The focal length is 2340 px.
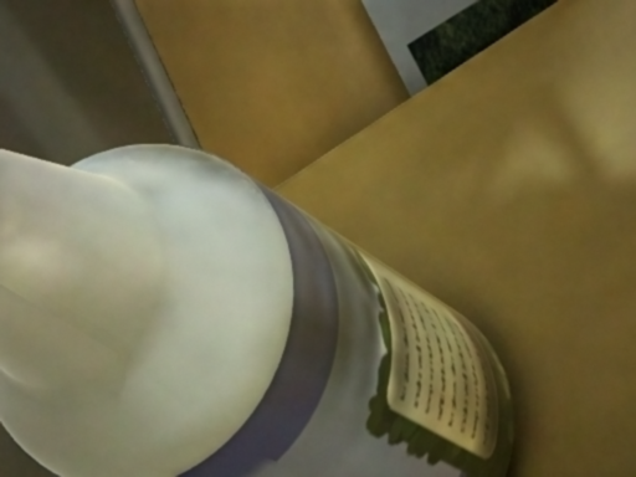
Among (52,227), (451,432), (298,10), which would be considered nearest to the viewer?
(52,227)

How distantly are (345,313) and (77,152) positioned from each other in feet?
1.555

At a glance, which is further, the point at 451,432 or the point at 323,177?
the point at 323,177

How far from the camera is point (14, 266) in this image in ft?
1.614

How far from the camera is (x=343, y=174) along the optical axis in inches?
28.31

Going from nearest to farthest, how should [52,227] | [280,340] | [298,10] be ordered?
1. [52,227]
2. [280,340]
3. [298,10]

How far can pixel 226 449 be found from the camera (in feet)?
1.789

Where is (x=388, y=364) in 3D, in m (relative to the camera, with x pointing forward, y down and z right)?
(0.591, 0.032, 0.018)

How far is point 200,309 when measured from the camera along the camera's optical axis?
1.746ft

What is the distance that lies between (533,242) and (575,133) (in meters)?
0.035

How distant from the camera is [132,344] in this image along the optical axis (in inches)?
20.68

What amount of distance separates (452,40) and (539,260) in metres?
0.099

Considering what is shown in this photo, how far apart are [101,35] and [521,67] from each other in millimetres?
469

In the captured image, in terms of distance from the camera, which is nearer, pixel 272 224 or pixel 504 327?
pixel 272 224

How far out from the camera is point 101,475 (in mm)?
548

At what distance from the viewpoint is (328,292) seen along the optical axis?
565mm

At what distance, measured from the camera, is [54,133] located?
101.6 cm

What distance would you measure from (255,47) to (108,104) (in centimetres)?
31.4

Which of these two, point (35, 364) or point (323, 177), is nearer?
point (35, 364)

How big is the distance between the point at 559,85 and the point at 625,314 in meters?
0.075

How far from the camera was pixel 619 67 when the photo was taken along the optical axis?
2.255 ft

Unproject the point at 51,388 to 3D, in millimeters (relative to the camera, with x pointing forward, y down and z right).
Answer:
(532, 34, -61)

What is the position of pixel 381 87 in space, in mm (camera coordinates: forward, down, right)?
(765, -49, 21)
